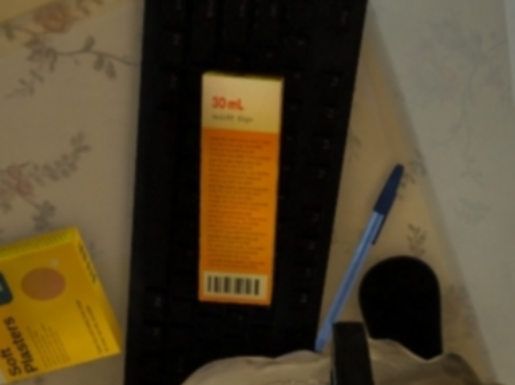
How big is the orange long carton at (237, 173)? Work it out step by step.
Real size ~ 13.4 cm
Edges: (231, 302), (243, 72)
Apparent size = sqrt((243 - 231)**2 + (302 - 72)**2) = 230 px
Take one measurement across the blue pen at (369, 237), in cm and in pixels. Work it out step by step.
Real size ~ 14.6 cm
Edges: (319, 354), (401, 164)
Apparent size = sqrt((401 - 319)**2 + (354 - 164)**2) = 207 px
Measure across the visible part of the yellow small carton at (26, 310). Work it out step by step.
Real size ~ 8.4 cm
Edges: (8, 244), (43, 372)
Apparent size = sqrt((43 - 8)**2 + (372 - 244)**2) = 133 px
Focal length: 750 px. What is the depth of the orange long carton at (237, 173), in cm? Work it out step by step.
Depth = focal length * real size / apparent size = 750 * 13.4 / 230 = 43.7 cm
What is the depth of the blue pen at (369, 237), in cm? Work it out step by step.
Depth = focal length * real size / apparent size = 750 * 14.6 / 207 = 52.9 cm
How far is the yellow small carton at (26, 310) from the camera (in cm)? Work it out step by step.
Depth = focal length * real size / apparent size = 750 * 8.4 / 133 = 47.4 cm
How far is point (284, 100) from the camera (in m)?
0.449
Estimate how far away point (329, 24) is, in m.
0.435
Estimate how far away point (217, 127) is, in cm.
41.4
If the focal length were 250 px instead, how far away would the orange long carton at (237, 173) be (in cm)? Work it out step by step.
Depth = focal length * real size / apparent size = 250 * 13.4 / 230 = 14.6 cm
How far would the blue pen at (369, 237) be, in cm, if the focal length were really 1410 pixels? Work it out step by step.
Depth = focal length * real size / apparent size = 1410 * 14.6 / 207 = 99.4 cm
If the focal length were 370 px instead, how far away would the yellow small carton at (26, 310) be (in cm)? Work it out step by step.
Depth = focal length * real size / apparent size = 370 * 8.4 / 133 = 23.4 cm
